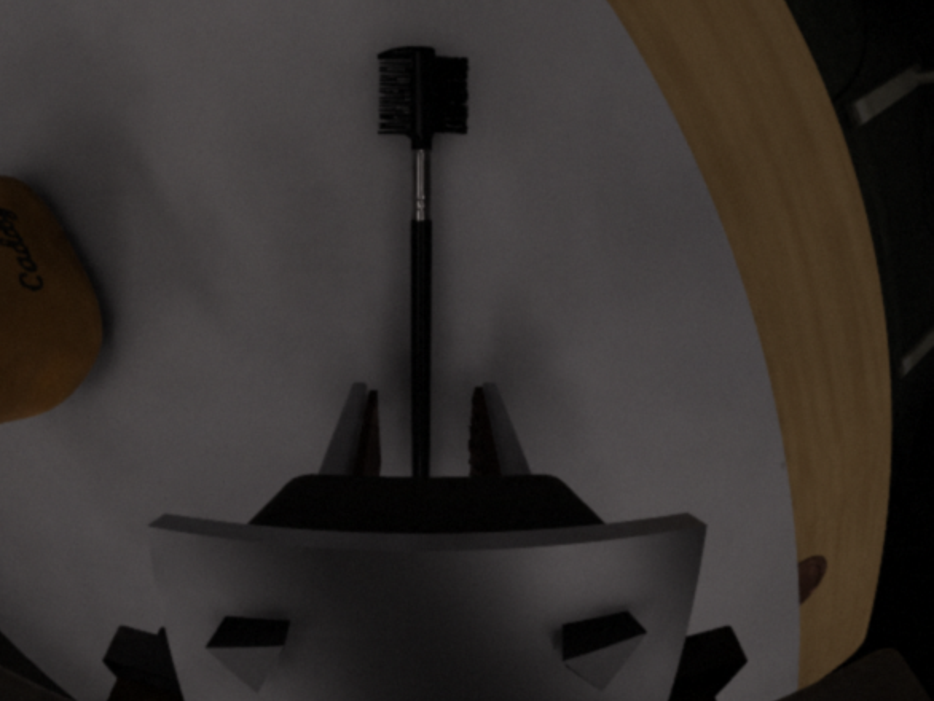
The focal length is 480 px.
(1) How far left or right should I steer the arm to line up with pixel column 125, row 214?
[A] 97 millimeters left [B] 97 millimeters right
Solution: [A]
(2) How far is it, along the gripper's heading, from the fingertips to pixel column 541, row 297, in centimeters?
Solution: 2.3 centimeters
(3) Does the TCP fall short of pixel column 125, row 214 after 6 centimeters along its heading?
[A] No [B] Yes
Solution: [A]
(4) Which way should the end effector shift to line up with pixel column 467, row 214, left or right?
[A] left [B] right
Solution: [B]
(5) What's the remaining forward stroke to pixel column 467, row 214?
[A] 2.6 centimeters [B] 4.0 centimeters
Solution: [A]
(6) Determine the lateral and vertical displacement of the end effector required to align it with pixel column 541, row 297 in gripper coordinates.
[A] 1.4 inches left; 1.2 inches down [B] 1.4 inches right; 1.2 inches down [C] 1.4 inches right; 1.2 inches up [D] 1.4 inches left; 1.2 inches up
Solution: [C]
